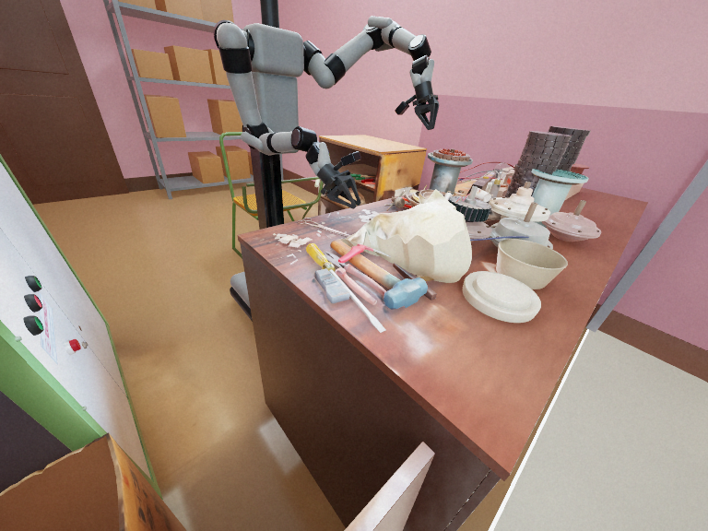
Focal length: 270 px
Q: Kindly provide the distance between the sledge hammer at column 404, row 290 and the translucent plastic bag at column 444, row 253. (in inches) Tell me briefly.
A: Best guess: 4.5 in.
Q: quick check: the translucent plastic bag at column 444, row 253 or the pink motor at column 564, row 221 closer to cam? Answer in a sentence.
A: The translucent plastic bag is the nearer one.
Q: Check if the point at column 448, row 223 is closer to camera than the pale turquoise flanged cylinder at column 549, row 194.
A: Yes.
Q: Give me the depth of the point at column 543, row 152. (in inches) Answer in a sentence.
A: Its depth is about 36.1 in.
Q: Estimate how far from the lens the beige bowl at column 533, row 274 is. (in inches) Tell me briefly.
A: 23.1 in, roughly.
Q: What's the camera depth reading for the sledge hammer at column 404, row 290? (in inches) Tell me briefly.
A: Roughly 20.0 in.
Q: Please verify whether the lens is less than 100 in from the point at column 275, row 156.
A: Yes.
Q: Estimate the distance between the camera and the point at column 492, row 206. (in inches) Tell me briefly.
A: 33.0 in.
